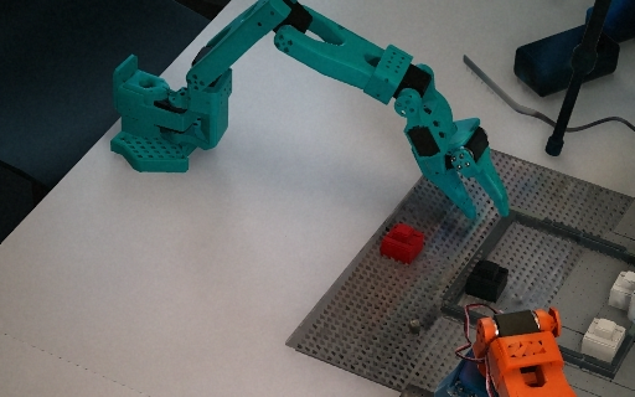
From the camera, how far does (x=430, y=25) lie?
234.1cm

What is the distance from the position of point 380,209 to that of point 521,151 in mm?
188

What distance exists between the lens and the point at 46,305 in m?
1.93

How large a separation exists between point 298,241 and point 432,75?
21.6 cm

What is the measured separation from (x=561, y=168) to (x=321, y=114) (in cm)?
26.9

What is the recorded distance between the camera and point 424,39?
7.604 feet

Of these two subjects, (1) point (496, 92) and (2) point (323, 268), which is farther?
(1) point (496, 92)

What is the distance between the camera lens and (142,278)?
1.97 meters

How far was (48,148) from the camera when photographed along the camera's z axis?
2577 mm

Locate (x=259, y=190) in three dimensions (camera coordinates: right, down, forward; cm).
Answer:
(-6.0, -0.8, 208.4)

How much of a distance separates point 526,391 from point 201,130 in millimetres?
685

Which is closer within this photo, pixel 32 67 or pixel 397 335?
pixel 397 335

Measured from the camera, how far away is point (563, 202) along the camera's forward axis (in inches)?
82.13

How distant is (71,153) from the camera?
101.40 inches

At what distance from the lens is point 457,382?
1.62 m

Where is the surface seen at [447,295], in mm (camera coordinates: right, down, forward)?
(126, 95, 1940)

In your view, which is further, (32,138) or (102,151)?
(32,138)
